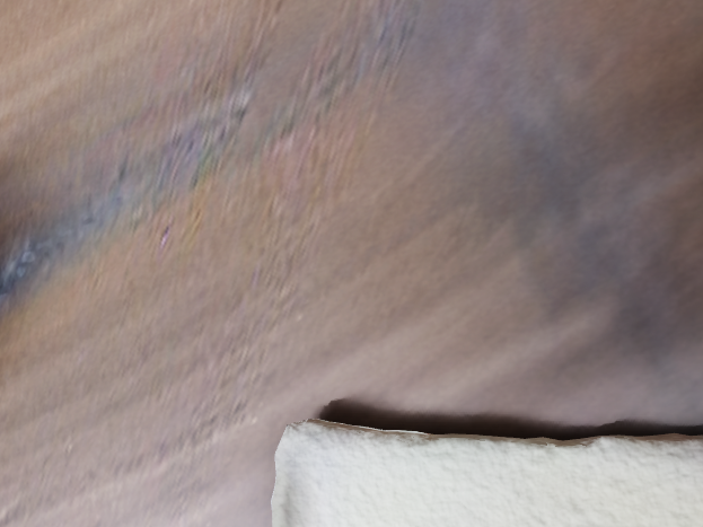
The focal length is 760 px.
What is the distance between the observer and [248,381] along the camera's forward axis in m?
0.202

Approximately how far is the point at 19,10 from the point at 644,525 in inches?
9.49

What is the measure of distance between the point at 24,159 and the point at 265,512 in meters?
0.136

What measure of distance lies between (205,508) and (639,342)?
117 mm

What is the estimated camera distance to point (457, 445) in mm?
169

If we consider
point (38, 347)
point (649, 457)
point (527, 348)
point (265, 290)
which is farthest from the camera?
point (38, 347)

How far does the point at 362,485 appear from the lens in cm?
17.2

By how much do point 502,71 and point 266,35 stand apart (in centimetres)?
7.0

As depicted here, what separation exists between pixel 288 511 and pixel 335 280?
5.9 centimetres

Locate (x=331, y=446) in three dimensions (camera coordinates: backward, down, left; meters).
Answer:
(-0.176, 0.042, 0.005)

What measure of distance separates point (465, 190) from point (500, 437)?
0.200ft

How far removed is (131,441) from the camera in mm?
211

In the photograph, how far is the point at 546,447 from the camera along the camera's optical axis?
0.165 metres

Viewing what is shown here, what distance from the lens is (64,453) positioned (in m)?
0.217

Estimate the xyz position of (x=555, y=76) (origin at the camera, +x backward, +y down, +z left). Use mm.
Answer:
(-188, -46, -51)

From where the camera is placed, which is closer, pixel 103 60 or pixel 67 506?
pixel 67 506

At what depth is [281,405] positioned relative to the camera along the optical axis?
19.7cm

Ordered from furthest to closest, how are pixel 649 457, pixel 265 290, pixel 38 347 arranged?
1. pixel 38 347
2. pixel 265 290
3. pixel 649 457

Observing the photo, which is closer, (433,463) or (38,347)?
(433,463)

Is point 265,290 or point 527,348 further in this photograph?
point 265,290

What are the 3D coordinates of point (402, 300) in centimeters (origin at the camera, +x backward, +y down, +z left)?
(-19.1, 0.9, -1.3)

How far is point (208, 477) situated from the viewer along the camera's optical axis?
0.659 feet

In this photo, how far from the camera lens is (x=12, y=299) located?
23.4cm
